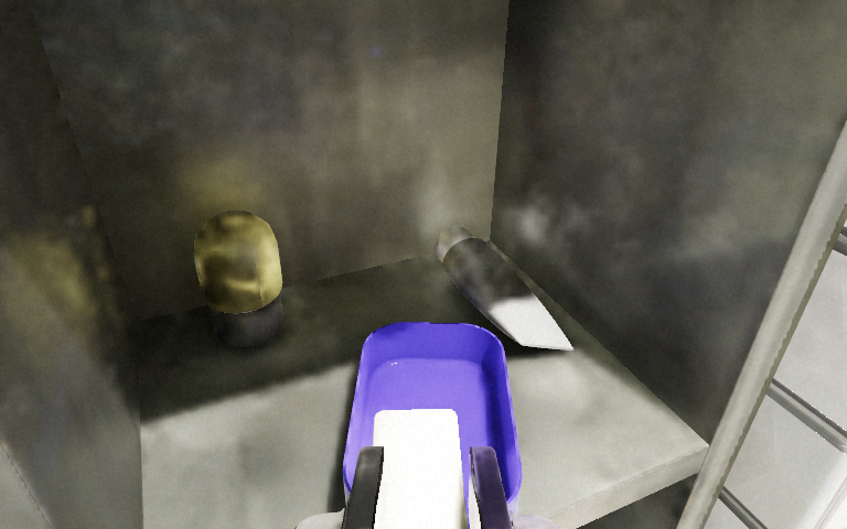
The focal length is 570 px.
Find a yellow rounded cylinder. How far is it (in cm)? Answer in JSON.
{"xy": [222, 265], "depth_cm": 27.6}
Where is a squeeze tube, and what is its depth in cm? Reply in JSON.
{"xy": [531, 323], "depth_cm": 30.2}
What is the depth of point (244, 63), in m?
0.28
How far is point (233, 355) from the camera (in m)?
0.30
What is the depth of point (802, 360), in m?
0.23
